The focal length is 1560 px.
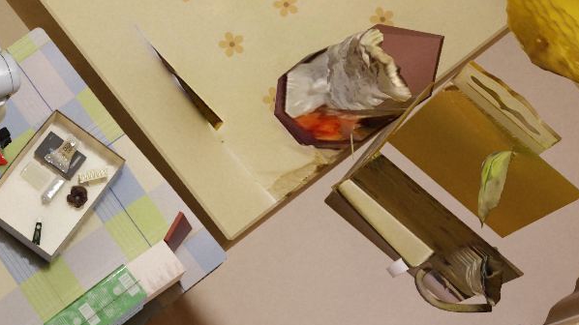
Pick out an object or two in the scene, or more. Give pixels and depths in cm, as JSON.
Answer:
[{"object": "black shaver box", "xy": [57, 142], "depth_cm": 438.3}, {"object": "dark red box", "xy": [174, 242], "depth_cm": 433.6}]

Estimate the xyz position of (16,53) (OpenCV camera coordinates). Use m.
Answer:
(-0.779, -0.311, 4.459)

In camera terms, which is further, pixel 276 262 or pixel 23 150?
pixel 276 262

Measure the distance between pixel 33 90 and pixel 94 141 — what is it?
0.247m

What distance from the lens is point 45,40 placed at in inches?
176.41

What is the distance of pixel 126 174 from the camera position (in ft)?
14.573

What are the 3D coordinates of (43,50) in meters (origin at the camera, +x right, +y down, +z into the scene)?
(-0.706, -0.321, 4.473)

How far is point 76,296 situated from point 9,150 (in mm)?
455

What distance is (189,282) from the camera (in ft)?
14.467

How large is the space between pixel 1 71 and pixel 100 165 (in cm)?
71.0

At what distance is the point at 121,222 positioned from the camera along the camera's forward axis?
173.67 inches

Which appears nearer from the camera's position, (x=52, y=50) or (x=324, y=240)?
(x=52, y=50)

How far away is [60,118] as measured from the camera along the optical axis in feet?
14.378

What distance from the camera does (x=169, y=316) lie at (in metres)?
5.115

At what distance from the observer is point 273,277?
17.062 ft

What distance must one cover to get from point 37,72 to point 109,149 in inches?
13.32

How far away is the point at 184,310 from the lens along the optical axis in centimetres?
512.7

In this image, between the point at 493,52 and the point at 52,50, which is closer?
the point at 52,50
